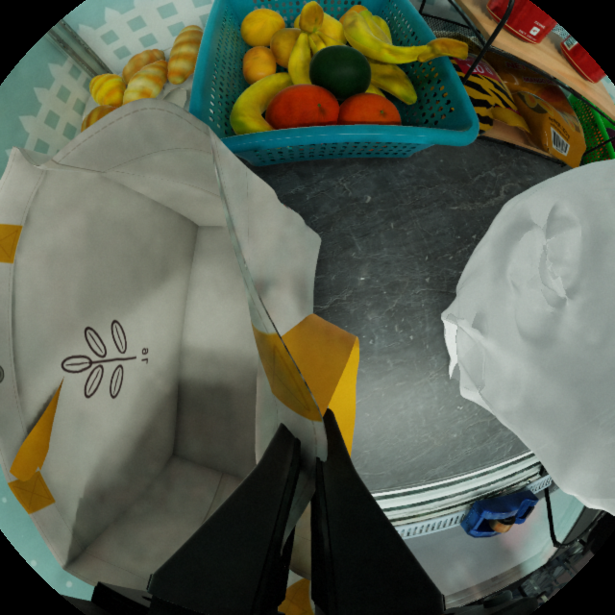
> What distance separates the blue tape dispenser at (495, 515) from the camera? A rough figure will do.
Around 24cm.
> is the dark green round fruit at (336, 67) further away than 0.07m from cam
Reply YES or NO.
YES
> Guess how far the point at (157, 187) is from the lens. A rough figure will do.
17cm.
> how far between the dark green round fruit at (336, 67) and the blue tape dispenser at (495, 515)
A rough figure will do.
The distance is about 62cm.
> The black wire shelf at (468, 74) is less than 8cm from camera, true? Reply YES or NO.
NO
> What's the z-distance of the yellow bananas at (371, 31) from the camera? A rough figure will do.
It's roughly 19cm from the lens.
